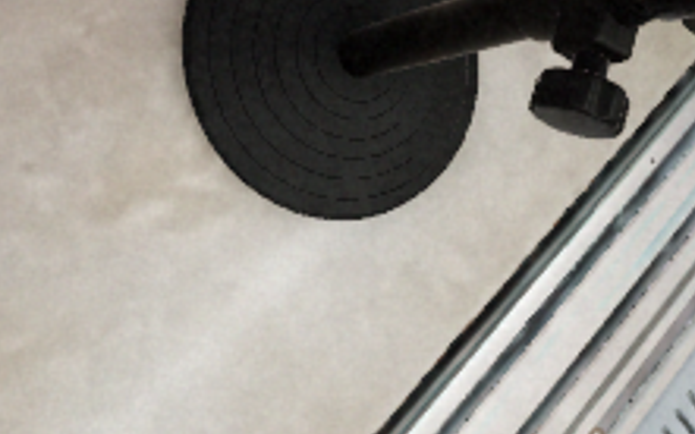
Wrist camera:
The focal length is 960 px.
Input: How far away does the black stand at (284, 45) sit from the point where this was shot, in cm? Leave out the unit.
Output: 33.0
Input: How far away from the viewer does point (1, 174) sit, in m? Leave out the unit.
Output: 0.299
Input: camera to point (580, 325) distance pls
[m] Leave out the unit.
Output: 0.407
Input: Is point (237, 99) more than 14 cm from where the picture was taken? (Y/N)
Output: Y
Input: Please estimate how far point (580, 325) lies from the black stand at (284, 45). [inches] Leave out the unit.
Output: 7.0
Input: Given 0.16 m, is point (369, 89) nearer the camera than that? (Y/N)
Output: N
